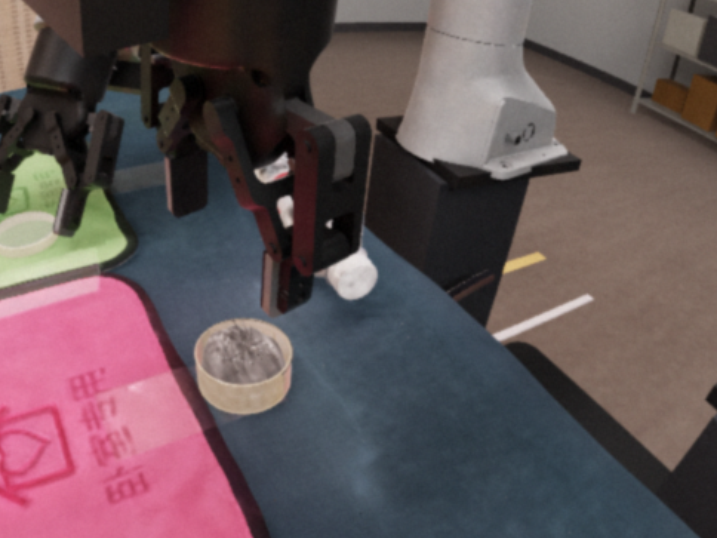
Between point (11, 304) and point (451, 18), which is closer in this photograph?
point (11, 304)

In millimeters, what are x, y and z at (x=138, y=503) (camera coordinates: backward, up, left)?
(-265, -121, 113)

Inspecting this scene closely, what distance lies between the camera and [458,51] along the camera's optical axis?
56.3 centimetres

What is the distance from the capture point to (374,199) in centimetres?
73.6

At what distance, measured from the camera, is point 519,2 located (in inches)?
20.96

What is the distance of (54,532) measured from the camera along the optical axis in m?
0.241

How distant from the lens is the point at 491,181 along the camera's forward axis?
61.7cm

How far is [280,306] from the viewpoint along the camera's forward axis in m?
0.252

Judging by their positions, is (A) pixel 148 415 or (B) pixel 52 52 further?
(B) pixel 52 52

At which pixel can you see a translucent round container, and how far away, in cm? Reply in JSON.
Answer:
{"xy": [254, 349], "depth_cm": 33.2}

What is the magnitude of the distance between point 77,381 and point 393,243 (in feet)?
1.513

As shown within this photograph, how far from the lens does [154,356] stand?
13.78 inches

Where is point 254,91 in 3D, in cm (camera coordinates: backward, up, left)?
(-19.7, 6.4, 3.7)

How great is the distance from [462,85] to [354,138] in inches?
17.01

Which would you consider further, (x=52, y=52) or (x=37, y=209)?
(x=37, y=209)

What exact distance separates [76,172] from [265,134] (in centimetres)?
28.1

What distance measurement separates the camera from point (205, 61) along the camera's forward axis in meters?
0.180

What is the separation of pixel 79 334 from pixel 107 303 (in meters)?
0.036
